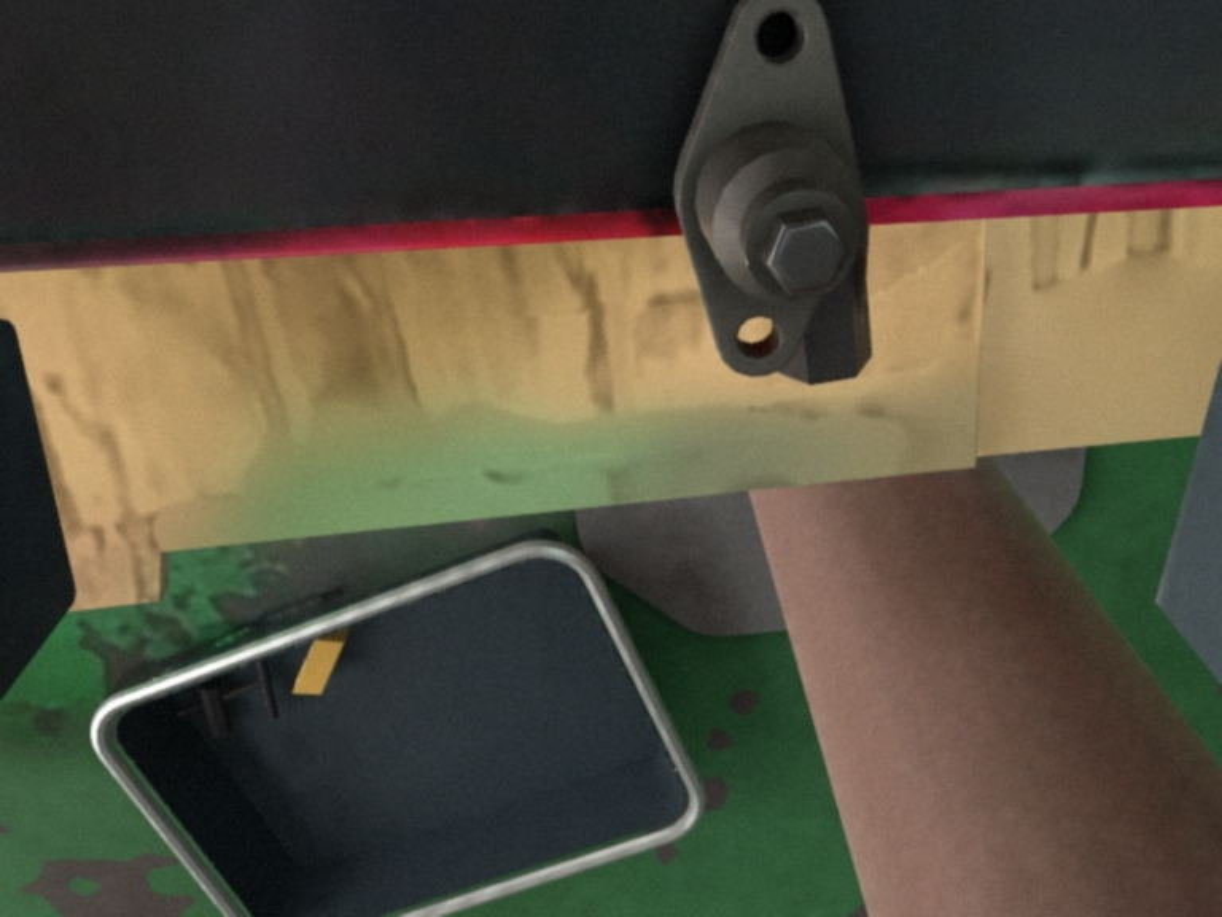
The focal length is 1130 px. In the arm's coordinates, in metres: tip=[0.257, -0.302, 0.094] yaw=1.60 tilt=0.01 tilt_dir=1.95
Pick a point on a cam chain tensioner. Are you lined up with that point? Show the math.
Cam chain tensioner: at (767, 172)
Going straight down, the gripper lands at: (601, 224)
Offset right in the image ≈ 0.016 m
Offset up in the image ≈ 0.012 m
Image right, in the arm's axes = (cos(yaw), sin(yaw)) = (cos(1.60), sin(1.60)) = (-0.029, 1.000)
Image up, in the arm's axes = (-sin(yaw), cos(yaw)) = (-1.000, -0.029)
Move = offset right * image right + offset up * image up = 0.016 * (-0.029, 1.000) + 0.012 * (-1.000, -0.029) = (-0.012, 0.016) m
New position = tip + move = (0.257, -0.302) + (-0.012, 0.016) = (0.245, -0.286) m
Distance to move = sqrt((-0.012)^2 + 0.016^2) = 0.02000 m
Lined up (within 0.02 m)? 0.02000 >= 0.02, so no
